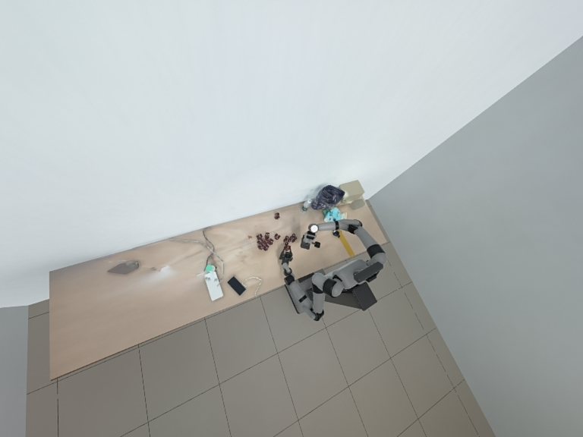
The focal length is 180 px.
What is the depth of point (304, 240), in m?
1.29
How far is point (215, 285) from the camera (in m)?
1.35
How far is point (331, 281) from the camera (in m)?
1.06
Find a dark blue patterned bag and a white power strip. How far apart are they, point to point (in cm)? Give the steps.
Dark blue patterned bag: pixel (329, 193), depth: about 168.9 cm
White power strip: pixel (213, 287), depth: about 134.2 cm
Offset across the image: about 120.1 cm
Depth offset = 168.9 - 134.2 = 34.7 cm
Straight-line distance = sqrt(offset across the image^2 + depth offset^2) = sqrt(120.1^2 + 34.7^2) = 125.0 cm
